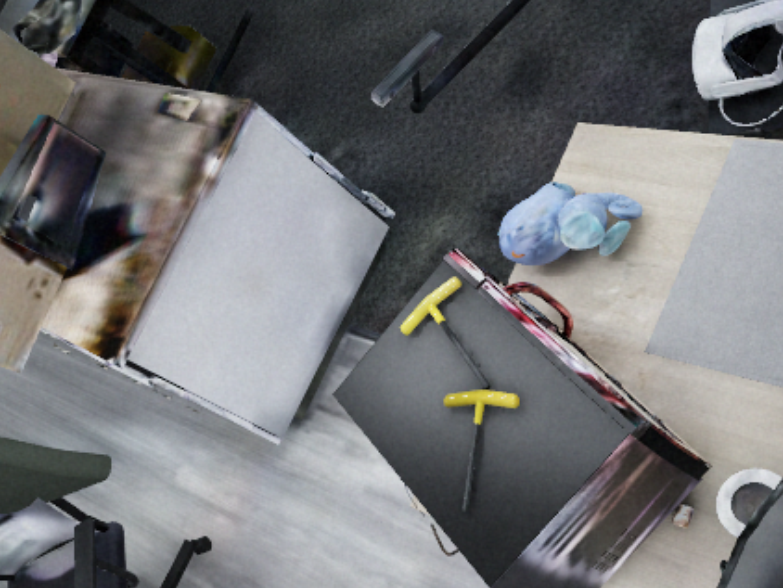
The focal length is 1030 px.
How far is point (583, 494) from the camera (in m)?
1.459
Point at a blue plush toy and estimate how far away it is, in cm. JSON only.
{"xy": [535, 217], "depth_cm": 187.8}
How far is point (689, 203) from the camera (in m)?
1.821
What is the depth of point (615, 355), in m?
1.807
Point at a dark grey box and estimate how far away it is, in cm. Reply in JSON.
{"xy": [585, 514], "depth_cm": 149.5}
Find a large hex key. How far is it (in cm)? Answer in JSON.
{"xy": [475, 397], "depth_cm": 159.6}
